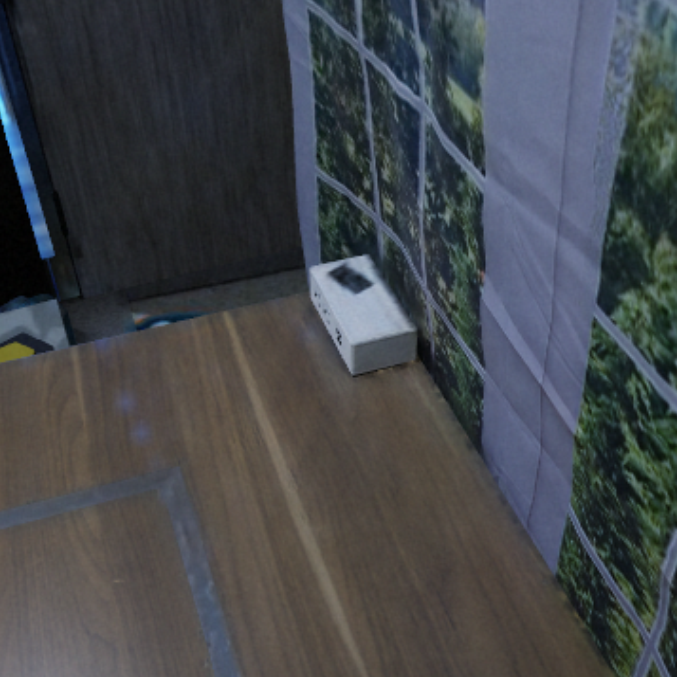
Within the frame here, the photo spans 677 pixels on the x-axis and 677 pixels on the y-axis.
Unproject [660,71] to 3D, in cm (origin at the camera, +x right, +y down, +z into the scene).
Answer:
(15.5, -12.9, 44.3)

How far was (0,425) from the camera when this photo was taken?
2.978ft

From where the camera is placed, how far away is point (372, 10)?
810mm

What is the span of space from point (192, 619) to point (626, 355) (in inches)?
16.02

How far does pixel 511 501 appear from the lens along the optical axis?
82.8 cm

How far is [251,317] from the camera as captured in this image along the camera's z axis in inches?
40.20

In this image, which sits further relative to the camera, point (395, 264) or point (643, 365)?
point (395, 264)

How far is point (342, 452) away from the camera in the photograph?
86.7 cm

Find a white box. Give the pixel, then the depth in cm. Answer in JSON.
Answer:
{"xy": [359, 308], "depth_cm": 95.3}

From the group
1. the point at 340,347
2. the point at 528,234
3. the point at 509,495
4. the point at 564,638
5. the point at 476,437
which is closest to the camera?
the point at 528,234

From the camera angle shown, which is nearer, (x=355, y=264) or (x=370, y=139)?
(x=370, y=139)

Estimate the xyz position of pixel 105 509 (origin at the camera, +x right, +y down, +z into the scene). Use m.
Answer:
(-0.210, 0.154, 0.825)

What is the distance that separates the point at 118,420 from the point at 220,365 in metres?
0.122

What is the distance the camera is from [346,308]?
37.54 inches

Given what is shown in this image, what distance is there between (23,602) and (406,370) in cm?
42.5

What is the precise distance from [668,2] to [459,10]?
22.3 cm

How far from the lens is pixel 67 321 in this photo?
6.899 feet

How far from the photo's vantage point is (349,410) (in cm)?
90.8
